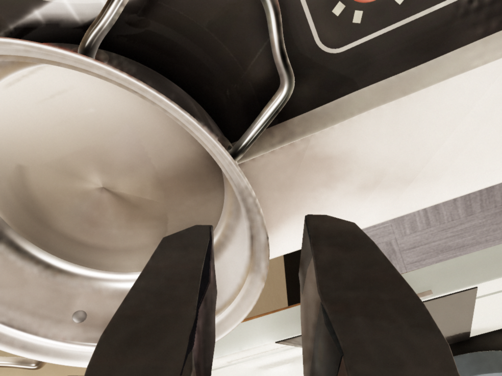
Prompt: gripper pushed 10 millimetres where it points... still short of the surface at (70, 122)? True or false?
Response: true

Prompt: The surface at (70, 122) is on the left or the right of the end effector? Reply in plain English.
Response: The answer is left.

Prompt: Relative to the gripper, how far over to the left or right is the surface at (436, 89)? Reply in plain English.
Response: Probably 48 millimetres to the right.

